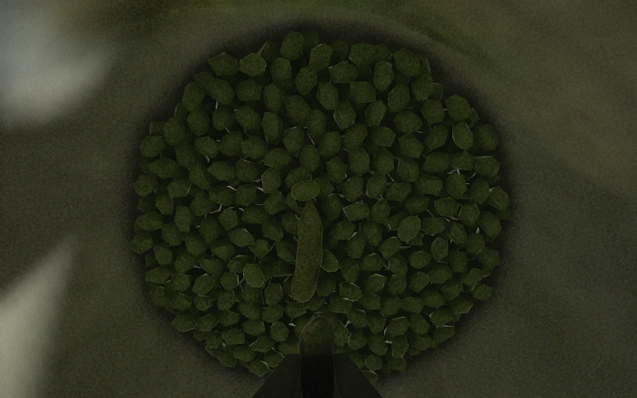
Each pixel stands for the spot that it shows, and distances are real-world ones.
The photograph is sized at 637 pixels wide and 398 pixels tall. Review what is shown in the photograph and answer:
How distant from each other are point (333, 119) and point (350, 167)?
2.3 cm

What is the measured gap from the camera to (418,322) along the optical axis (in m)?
0.200

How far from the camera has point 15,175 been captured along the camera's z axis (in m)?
0.118

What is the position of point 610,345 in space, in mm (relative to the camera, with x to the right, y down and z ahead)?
(103, 52, 134)

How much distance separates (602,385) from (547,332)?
1.18 inches

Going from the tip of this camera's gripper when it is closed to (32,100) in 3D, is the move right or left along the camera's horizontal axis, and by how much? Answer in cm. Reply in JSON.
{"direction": "left", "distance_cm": 7.9}

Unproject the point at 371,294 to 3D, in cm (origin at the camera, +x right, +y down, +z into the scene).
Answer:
(2.7, 5.0, 19.8)

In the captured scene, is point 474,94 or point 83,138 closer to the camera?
point 83,138

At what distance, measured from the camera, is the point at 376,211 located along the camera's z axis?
182 millimetres

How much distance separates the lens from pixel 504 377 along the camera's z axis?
0.570ft

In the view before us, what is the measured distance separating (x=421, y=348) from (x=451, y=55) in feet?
0.485

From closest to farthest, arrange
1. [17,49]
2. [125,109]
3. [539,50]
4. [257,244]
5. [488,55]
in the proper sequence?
[17,49] < [539,50] < [488,55] < [125,109] < [257,244]

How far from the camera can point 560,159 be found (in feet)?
0.473

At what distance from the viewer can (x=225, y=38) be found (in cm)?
16.2

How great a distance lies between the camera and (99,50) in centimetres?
11.2

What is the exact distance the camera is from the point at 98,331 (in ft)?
0.548

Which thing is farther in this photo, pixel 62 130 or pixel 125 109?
pixel 125 109

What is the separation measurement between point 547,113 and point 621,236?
48 millimetres

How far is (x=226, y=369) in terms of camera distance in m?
0.217

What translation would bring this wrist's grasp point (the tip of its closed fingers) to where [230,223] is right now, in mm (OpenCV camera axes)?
(-42, -37, 75)

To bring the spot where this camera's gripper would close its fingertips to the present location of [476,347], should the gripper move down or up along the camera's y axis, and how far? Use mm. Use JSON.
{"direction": "down", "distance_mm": 28}

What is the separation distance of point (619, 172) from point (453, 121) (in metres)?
0.071

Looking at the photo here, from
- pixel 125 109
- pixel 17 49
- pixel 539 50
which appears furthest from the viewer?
pixel 125 109

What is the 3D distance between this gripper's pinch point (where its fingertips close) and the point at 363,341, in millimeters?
102

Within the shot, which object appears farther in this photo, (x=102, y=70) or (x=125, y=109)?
(x=125, y=109)

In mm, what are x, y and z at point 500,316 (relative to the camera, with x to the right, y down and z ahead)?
(92, 59, 192)
